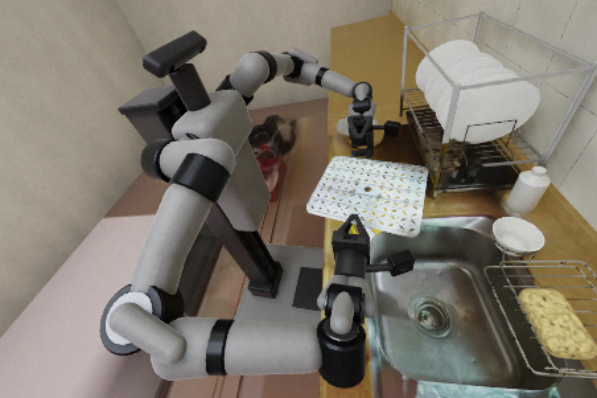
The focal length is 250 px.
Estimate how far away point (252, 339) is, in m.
0.315
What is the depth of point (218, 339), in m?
0.316
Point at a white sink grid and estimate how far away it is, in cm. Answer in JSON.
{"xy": [382, 189], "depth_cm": 57.7}
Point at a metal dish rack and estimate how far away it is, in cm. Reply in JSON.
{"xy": [576, 101], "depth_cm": 51.0}
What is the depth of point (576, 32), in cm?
53.4
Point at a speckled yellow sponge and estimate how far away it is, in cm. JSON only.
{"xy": [548, 316], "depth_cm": 37.4}
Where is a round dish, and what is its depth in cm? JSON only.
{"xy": [505, 228], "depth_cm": 47.1}
